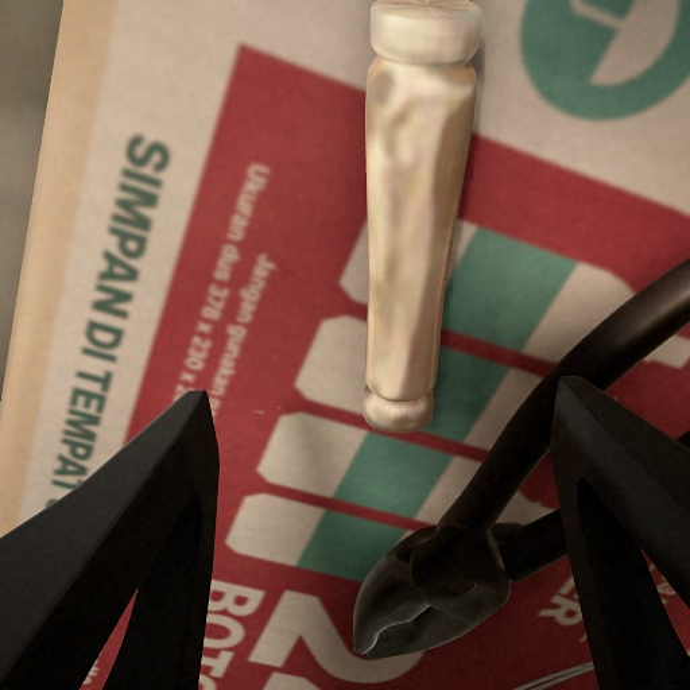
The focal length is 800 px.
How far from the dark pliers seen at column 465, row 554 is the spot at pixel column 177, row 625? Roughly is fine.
Looks like 10 centimeters.

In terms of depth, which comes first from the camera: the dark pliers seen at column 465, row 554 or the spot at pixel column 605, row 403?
Going with the spot at pixel column 605, row 403.

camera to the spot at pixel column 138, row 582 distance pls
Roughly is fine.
That's 8 centimeters.

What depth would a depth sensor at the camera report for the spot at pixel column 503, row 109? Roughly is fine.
Approximately 14 centimeters.

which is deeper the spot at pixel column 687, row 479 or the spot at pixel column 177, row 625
Farther: the spot at pixel column 177, row 625

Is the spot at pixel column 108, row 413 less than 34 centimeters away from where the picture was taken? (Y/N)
Y

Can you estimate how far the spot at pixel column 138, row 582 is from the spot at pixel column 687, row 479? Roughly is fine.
Looks like 6 centimeters.

